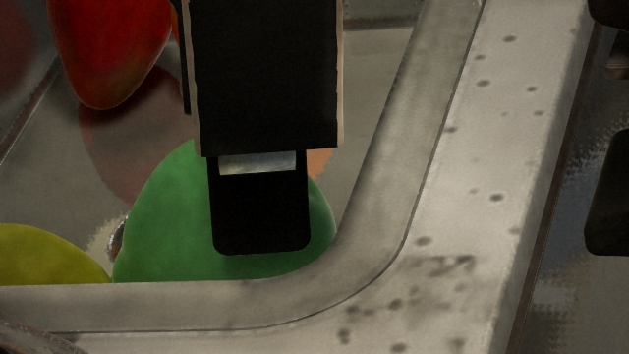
Of pixel (20, 129) and pixel (283, 303), the one with the larger depth is pixel (20, 129).
Comparing how far pixel (32, 53) and pixel (344, 247) are from the camera, the farther is pixel (32, 53).
Straight-line distance, pixel (132, 285) to pixel (344, 247): 4.4 cm.
Pixel (612, 353) is at a depth of 51.4 cm.
